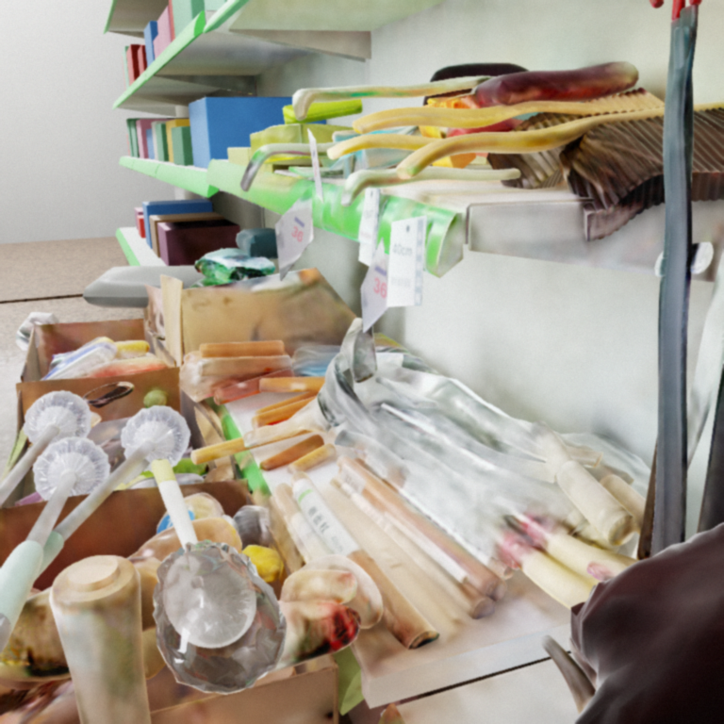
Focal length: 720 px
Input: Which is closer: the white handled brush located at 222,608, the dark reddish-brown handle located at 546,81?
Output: white handled brush
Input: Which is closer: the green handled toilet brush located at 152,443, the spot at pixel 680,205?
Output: spot at pixel 680,205
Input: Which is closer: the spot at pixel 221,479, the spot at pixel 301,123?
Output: spot at pixel 301,123
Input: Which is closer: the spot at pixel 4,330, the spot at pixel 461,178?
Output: spot at pixel 461,178
